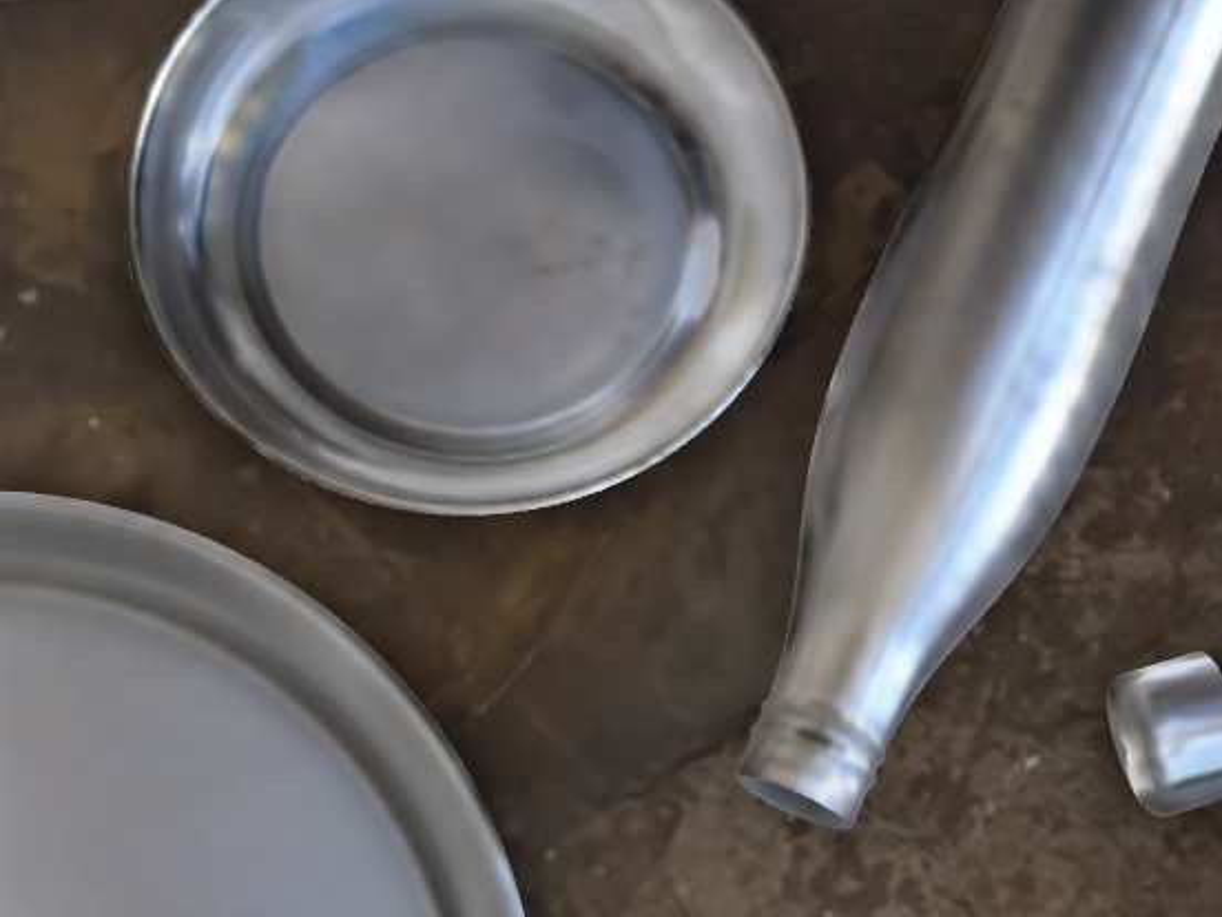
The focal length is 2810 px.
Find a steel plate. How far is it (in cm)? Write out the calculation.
Position in the image: (430, 284)
Opposite edges: (122, 202), (812, 202)
Apparent span = 812 - 122 = 690 px
True span: about 17.9 cm
Distance = focal length * true span / apparent span = 2810 * 17.9 / 690 = 72.9 cm
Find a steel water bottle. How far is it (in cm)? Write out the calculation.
Position in the image: (1074, 218)
Opposite edges: (861, 302), (1108, 412)
Apparent span = sqrt((1108 - 861)^2 + (412 - 302)^2) = 270 px
True span: about 6.7 cm
Distance = focal length * true span / apparent span = 2810 * 6.7 / 270 = 69.7 cm
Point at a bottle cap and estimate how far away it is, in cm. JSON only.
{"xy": [1185, 751], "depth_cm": 68.4}
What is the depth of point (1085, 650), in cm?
72.8
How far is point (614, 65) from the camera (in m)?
0.78
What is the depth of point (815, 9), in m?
0.78
